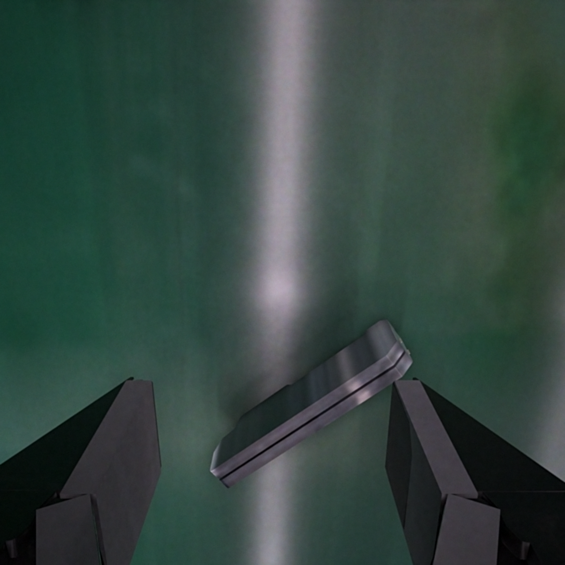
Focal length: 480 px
point (422, 419) camera range	99 mm
depth of point (13, 563)	78 mm
point (28, 530) or point (78, 419) in front	point (28, 530)
point (560, 556) camera range	69 mm
point (480, 466) distance from lens	87 mm
point (422, 419) distance from point (462, 547)	31 mm
true distance point (480, 466) to point (78, 419)	80 mm
